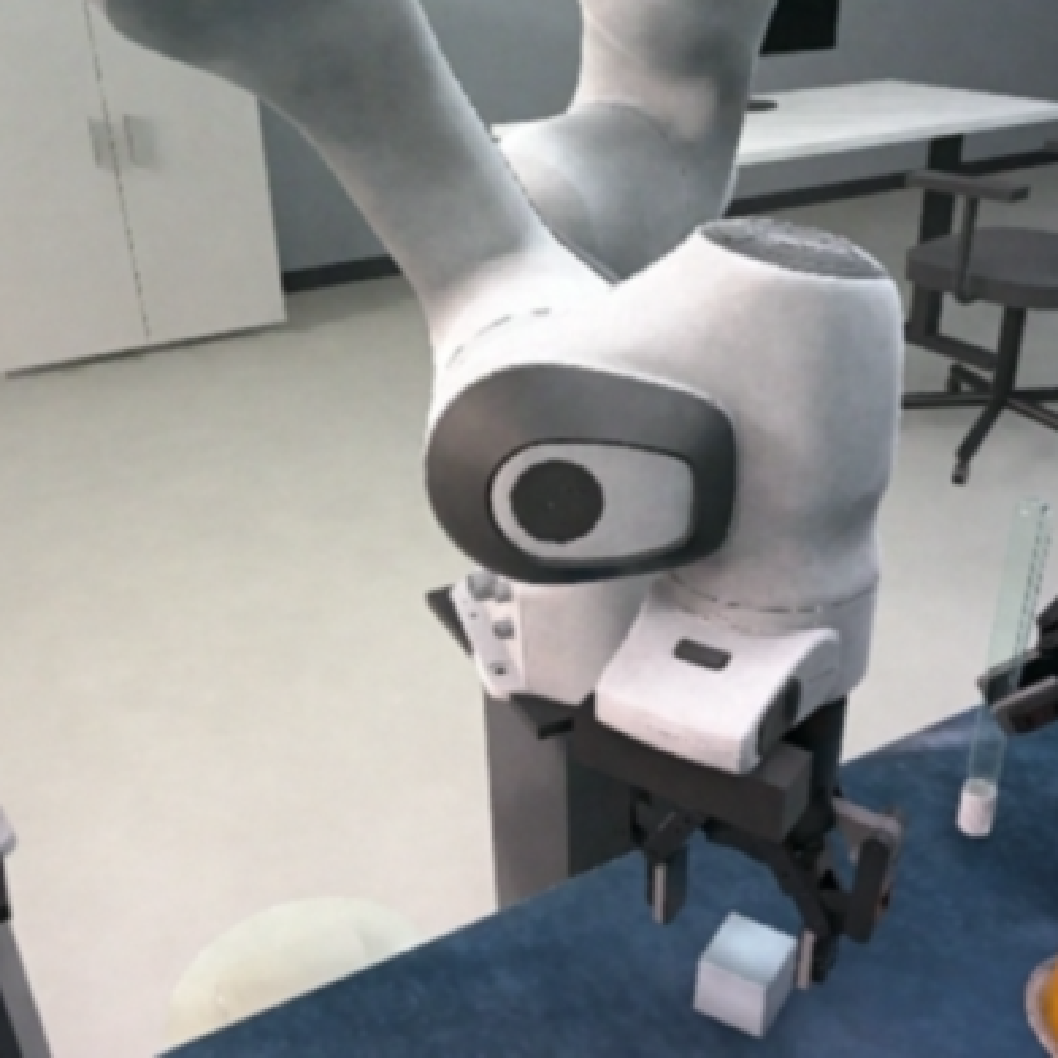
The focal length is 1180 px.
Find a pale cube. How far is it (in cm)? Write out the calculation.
Location: (740, 961)
Endpoints: (724, 1022), (767, 925)
Span in pixels = sqrt((767 - 724)**2 + (1022 - 925)**2) = 106 px
Physical span ~ 5.1 cm
Depth = focal length * physical span / span in pixels = 1180 * 5.1 / 106 = 56.8 cm
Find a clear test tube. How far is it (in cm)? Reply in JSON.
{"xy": [1013, 615], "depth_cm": 61.9}
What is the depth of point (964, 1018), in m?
0.586
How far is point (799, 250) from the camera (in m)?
0.403
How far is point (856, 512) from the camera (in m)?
0.433
